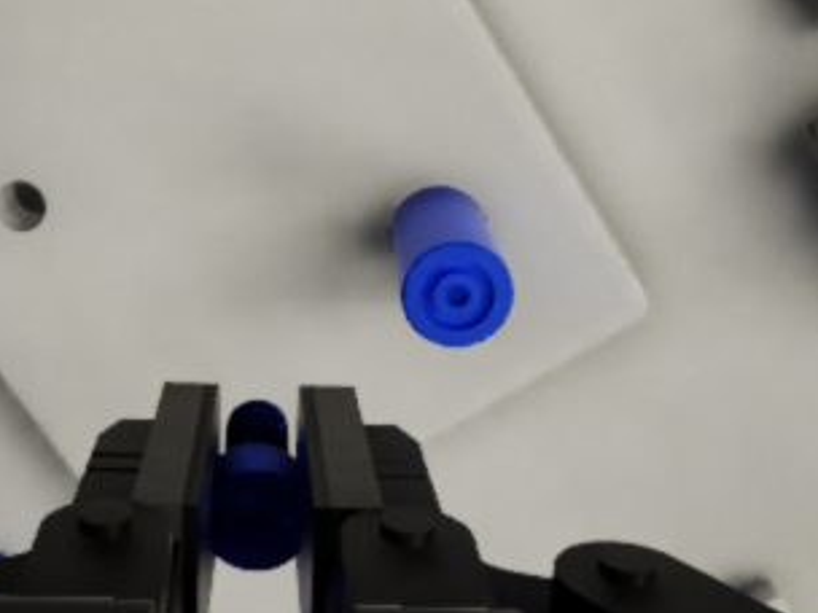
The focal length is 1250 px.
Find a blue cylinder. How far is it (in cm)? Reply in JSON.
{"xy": [448, 313], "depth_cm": 18.2}
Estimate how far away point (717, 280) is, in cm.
22.7
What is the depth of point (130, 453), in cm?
14.1
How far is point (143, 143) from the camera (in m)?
0.215
